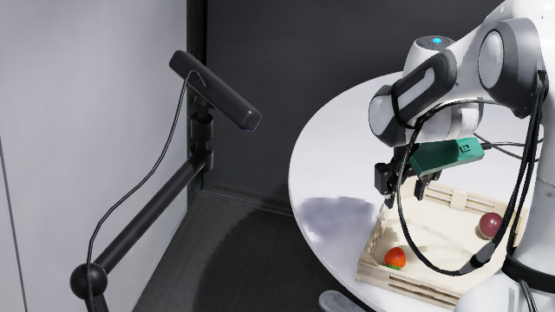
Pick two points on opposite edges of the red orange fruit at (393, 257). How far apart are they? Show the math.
True size: about 4.2 cm
Edges: (387, 251), (403, 266)
Apparent size = sqrt((403 - 387)^2 + (266 - 251)^2) = 22 px
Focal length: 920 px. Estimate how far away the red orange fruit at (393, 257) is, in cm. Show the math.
Depth = focal length * true size / apparent size = 920 * 4.2 / 22 = 175.6 cm
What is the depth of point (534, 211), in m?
1.070
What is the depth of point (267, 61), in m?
2.758
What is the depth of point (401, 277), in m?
1.757
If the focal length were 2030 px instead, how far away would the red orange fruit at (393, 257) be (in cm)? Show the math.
Depth = focal length * true size / apparent size = 2030 * 4.2 / 22 = 387.5 cm
